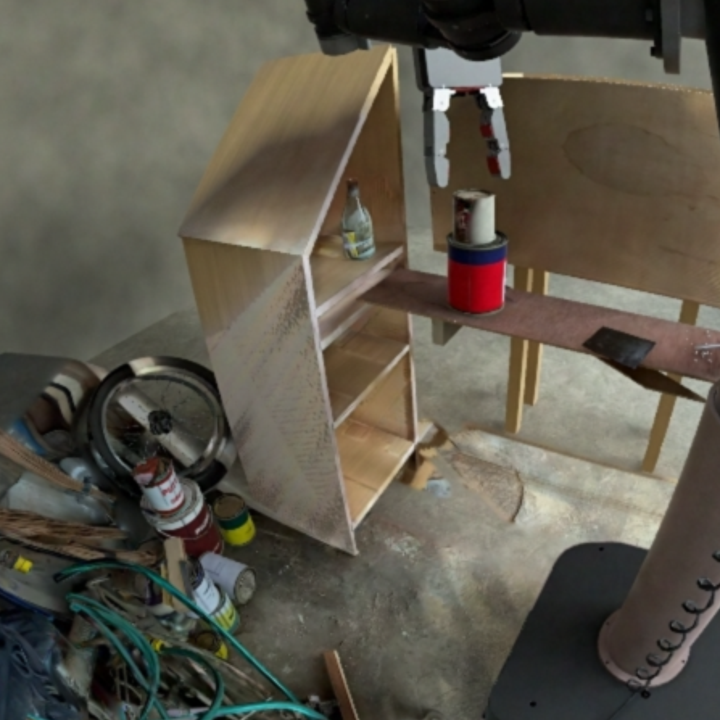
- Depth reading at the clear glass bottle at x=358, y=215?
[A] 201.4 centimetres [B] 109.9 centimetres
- B
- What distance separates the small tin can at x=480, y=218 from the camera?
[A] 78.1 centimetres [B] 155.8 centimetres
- A
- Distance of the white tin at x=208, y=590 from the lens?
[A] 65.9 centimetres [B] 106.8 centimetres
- B
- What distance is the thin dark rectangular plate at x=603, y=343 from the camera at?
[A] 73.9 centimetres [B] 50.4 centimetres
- A
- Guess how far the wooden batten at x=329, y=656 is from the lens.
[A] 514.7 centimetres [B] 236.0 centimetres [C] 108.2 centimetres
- C
